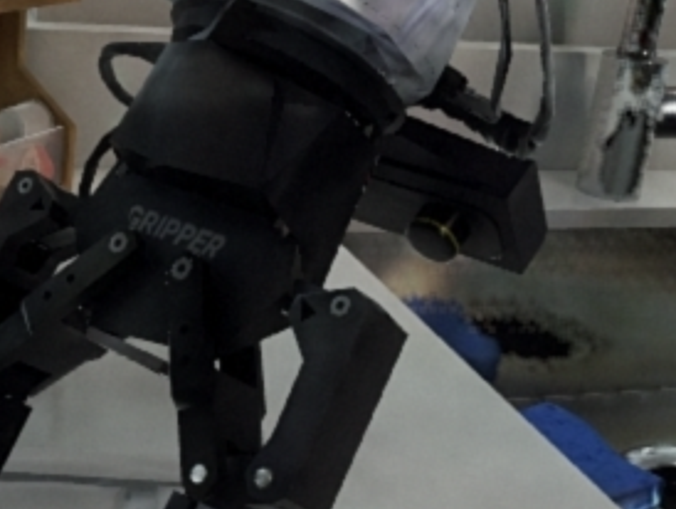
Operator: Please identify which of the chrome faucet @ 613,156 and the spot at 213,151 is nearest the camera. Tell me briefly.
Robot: Going with the spot at 213,151.
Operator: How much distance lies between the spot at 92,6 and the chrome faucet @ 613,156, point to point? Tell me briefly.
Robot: Close to 413 mm.
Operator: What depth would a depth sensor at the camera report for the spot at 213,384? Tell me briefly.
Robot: About 309 mm from the camera.
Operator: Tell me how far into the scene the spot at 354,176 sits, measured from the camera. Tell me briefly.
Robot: 343 mm or so.
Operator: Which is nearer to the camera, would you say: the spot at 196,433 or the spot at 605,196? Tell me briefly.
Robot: Closer: the spot at 196,433
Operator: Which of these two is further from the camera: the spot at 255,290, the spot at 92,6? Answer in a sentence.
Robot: That's the spot at 92,6.
